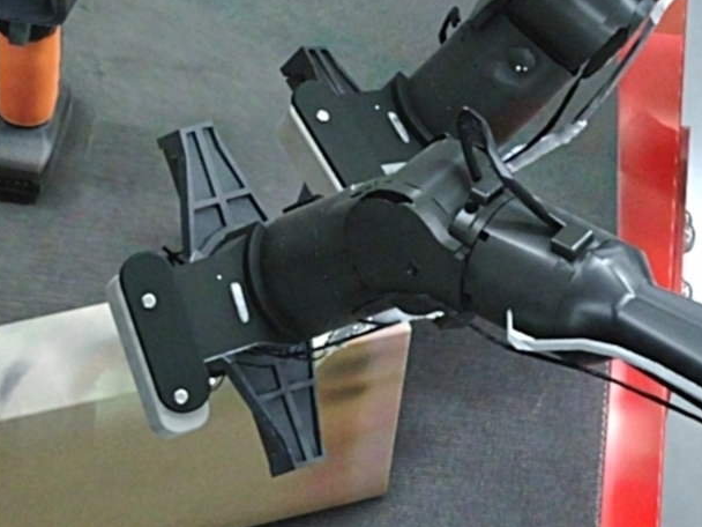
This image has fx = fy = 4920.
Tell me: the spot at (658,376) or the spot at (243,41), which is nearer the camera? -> spot at (658,376)
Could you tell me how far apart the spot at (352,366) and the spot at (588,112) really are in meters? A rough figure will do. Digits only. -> 0.2
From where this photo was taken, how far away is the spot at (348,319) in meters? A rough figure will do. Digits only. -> 2.2
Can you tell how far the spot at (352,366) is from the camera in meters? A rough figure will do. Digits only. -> 2.3
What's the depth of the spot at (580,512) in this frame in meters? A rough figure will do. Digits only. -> 2.5
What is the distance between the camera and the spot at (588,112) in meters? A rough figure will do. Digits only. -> 2.4
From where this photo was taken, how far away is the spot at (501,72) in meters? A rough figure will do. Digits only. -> 2.4
